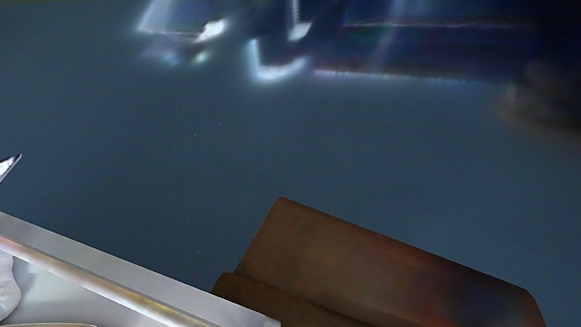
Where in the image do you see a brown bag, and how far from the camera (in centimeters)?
(419, 288), 28.5 centimeters

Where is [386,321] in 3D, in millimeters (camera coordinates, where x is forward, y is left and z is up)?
(276, -98, -160)

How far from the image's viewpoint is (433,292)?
0.917ft

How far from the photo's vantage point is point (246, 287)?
1.051ft

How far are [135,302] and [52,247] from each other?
14.7 cm

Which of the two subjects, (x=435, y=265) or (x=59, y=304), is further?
(x=435, y=265)

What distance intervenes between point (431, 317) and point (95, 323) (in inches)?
11.66

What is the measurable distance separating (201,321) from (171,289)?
0.201 ft

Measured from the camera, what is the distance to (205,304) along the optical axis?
22.0cm

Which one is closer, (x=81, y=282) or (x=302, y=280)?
(x=81, y=282)

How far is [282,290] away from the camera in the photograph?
318 millimetres

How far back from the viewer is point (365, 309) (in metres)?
0.287

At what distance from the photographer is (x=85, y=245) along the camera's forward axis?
280 mm

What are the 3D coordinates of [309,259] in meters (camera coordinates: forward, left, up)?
(0.332, -0.024, -0.115)

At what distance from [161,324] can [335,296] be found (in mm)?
168

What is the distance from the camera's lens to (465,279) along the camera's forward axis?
28.1 centimetres

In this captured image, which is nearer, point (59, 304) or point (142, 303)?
point (142, 303)

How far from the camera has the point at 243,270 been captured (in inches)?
13.73
